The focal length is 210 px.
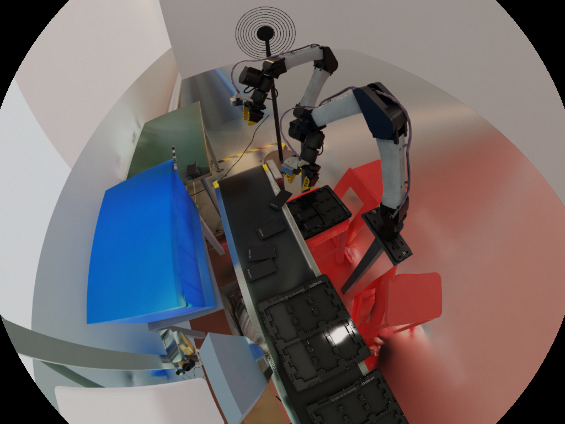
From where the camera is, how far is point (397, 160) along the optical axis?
0.415m

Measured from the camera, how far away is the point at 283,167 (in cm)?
61.7

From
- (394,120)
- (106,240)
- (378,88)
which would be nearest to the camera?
(394,120)

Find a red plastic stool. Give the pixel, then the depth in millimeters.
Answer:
(340, 249), 1178 millimeters

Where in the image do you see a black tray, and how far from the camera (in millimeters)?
(326, 343), 460 millimeters

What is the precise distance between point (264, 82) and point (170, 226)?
589 mm

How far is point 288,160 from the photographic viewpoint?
62.4cm

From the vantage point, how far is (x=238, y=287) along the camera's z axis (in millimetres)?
1086

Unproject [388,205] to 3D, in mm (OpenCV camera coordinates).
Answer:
(284, -17, 505)

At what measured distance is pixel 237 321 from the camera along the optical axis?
101.4 centimetres

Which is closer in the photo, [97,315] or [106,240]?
[97,315]

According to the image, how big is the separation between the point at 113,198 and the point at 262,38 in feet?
4.482

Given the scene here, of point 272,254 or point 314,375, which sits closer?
point 314,375

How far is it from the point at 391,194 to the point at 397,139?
0.505 feet

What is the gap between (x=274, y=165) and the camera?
86.5 cm

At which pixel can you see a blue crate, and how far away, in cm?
(171, 282), 45.3 cm

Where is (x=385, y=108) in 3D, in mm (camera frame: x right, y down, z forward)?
(218, -219, 364)

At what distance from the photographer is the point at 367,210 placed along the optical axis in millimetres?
1102

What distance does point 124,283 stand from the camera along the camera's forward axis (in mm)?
451

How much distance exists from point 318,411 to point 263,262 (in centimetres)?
46.4
